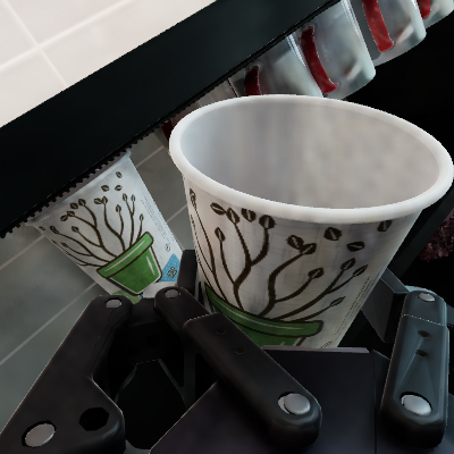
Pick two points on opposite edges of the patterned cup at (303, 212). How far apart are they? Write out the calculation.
Physical size ~ 8.3 cm
Endpoints: (178, 123), (384, 269)
Size in the image = sqrt((384 - 178)**2 + (269 - 123)**2) = 252 px
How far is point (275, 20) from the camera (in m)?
0.28
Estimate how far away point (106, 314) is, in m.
0.11
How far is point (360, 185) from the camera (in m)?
0.15
